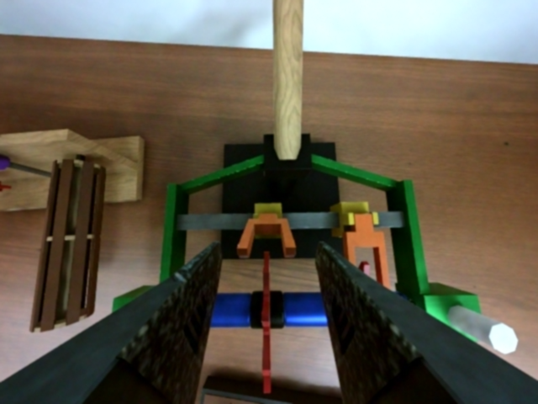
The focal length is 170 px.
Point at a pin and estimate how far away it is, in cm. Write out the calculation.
Position in the image: (500, 337)
Endpoints: (477, 339), (488, 317)
Size in the image = sqrt((488 - 477)^2 + (339 - 317)^2) = 25 px
Physical size: about 1.4 cm
Depth = focal length * physical size / size in the image = 170 * 1.4 / 25 = 9.5 cm
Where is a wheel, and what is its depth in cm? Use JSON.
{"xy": [264, 317], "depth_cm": 9.0}
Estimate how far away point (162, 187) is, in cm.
27.3
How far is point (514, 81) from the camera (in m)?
0.297
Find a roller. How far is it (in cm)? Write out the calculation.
Position in the image: (55, 299)
Endpoints: (60, 327), (84, 160)
Size in the image = sqrt((84 - 60)^2 + (327 - 160)^2) = 169 px
Physical size: about 17.2 cm
Depth = focal length * physical size / size in the image = 170 * 17.2 / 169 = 17.3 cm
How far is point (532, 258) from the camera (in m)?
0.248
